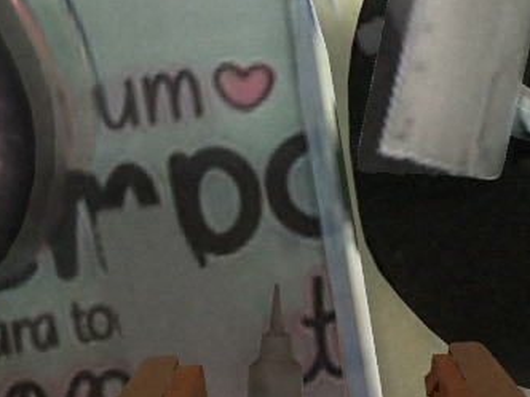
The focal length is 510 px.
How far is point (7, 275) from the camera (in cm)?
14.5
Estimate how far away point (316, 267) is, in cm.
14.9
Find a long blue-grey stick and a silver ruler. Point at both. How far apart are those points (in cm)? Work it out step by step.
Long blue-grey stick: pixel (350, 314), depth ~ 14.4 cm
Silver ruler: pixel (433, 3), depth ~ 13.0 cm
Gap in the image plane ~ 8.2 cm
Depth gap = 14.4 - 13.0 = 1.4 cm
Distance = sqrt(gap in the image plane**2 + depth gap**2) = sqrt(8.2**2 + 1.4**2) = 8.3 cm
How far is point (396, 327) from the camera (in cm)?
15.4
